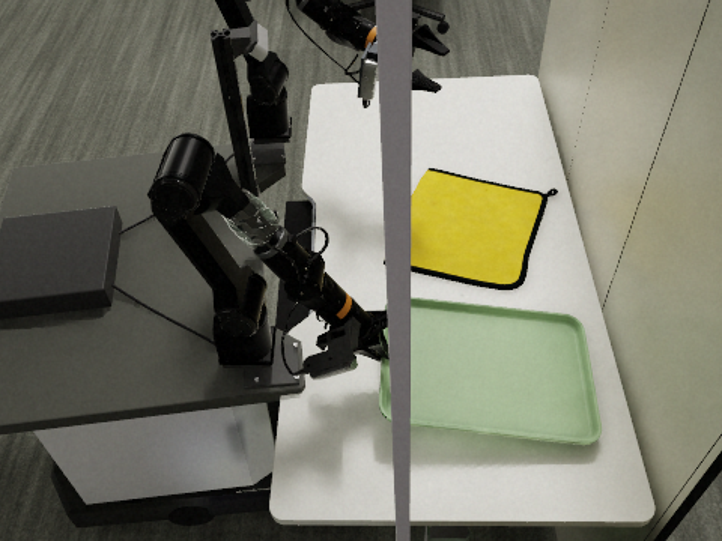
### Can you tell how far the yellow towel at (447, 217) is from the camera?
~1.5 m

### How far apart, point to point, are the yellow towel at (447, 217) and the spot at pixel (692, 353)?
~0.7 m

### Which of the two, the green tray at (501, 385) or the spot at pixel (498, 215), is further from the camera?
The spot at pixel (498, 215)

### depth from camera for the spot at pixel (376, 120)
~1.8 m

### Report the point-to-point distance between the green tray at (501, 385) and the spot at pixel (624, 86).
~0.5 m

